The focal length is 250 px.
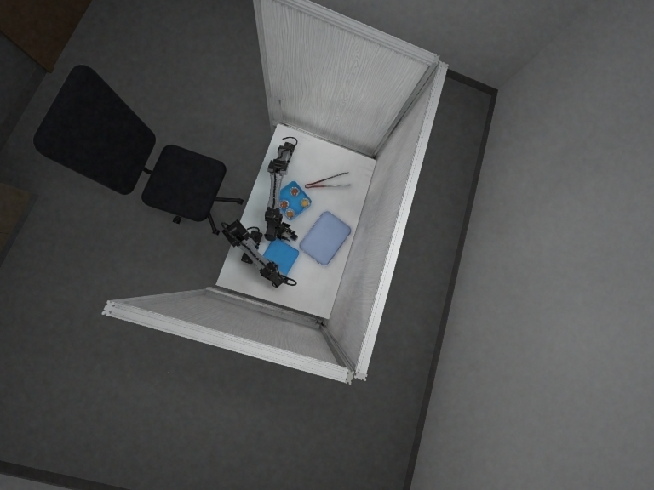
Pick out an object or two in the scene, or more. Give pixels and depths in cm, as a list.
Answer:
- blue box (291, 201): 161.2 cm
- purple tray (327, 244): 160.8 cm

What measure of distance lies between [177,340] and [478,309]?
2.460m

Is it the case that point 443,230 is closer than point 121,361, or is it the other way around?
point 121,361

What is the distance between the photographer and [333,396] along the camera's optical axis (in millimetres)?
2196

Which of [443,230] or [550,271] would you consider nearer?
[550,271]

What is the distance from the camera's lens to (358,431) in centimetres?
218.8

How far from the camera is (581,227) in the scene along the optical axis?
4.801 ft

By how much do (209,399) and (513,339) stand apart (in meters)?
2.307

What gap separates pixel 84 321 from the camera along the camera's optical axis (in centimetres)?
201.1

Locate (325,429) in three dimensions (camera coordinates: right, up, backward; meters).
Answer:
(-0.011, -1.571, -2.154)

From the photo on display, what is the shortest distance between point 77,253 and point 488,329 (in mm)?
3280

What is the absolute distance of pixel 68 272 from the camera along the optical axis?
2.039m

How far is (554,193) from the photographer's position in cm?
169.8

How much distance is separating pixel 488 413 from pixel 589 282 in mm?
1012

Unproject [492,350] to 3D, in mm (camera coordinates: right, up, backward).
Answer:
(1160, -743, -1770)

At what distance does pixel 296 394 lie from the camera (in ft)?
7.080

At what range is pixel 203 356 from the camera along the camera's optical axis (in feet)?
6.875

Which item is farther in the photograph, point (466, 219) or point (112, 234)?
point (466, 219)
